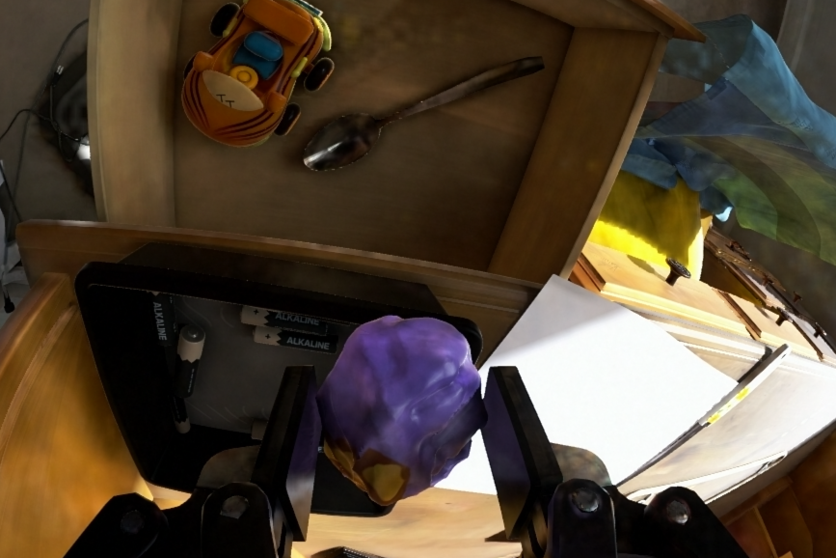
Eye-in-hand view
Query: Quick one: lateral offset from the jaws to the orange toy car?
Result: My estimate is 3.5 inches left.
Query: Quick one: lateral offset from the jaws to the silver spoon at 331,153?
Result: My estimate is 1.8 inches left.
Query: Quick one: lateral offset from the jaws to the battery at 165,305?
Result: My estimate is 4.5 inches left.
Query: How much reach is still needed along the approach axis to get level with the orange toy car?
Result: 7.5 inches in the pointing direction.
